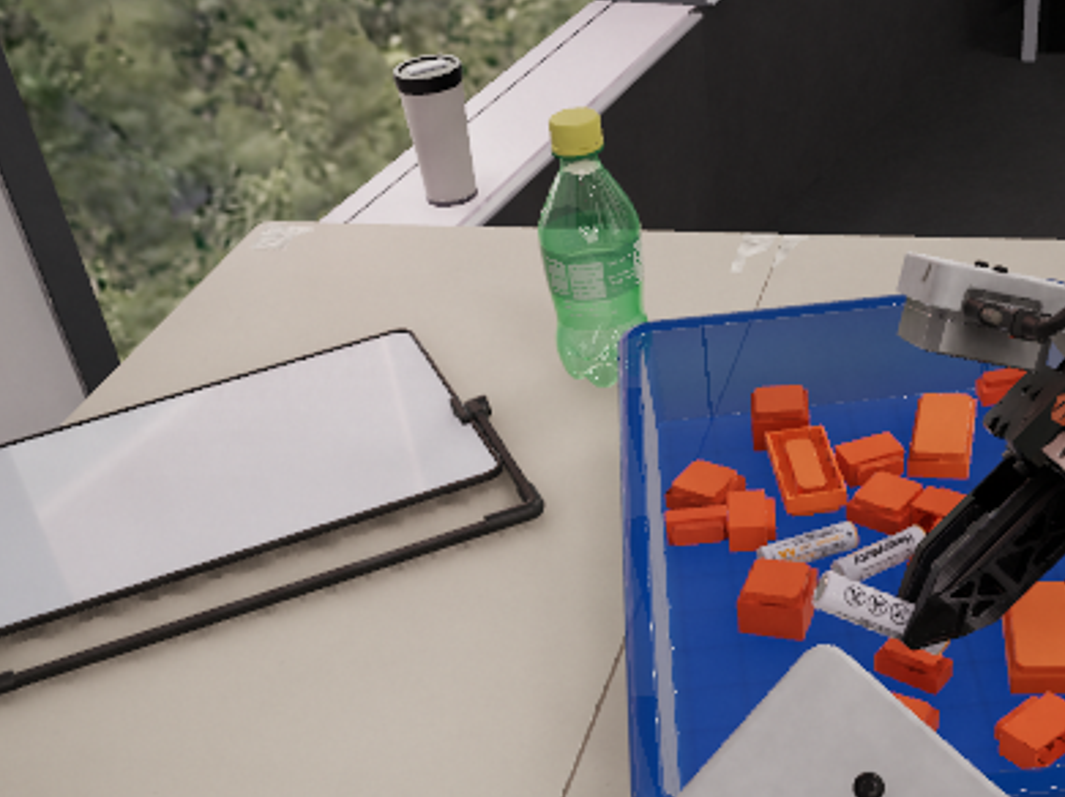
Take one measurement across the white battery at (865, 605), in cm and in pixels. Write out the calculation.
Physical span: about 3.3 cm
Endpoints: (816, 586), (906, 622)
Span in the image = sqrt((906 - 816)^2 + (622 - 586)^2) = 97 px
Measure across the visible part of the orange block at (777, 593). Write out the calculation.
Physical span: about 3.7 cm
Endpoints: (771, 635), (782, 559)
Span in the image = sqrt((782 - 771)^2 + (635 - 559)^2) = 77 px
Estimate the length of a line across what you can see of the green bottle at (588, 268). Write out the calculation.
Physical span: about 5.7 cm
Endpoints: (546, 276), (643, 259)
Span in the image = sqrt((643 - 546)^2 + (276 - 259)^2) = 98 px
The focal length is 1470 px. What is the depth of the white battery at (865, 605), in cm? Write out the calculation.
Depth = focal length * physical span / span in the image = 1470 * 3.3 / 97 = 50.0 cm
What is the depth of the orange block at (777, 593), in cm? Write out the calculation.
Depth = focal length * physical span / span in the image = 1470 * 3.7 / 77 = 70.6 cm
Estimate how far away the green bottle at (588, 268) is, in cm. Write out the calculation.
Depth = focal length * physical span / span in the image = 1470 * 5.7 / 98 = 85.5 cm
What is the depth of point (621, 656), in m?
0.70
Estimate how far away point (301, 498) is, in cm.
81.3
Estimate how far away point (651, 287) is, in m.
0.98
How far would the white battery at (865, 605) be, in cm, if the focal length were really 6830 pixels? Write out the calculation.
Depth = focal length * physical span / span in the image = 6830 * 3.3 / 97 = 232.4 cm
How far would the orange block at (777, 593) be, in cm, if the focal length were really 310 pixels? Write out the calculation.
Depth = focal length * physical span / span in the image = 310 * 3.7 / 77 = 14.9 cm
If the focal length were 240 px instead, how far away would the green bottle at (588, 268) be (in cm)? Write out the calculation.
Depth = focal length * physical span / span in the image = 240 * 5.7 / 98 = 14.0 cm
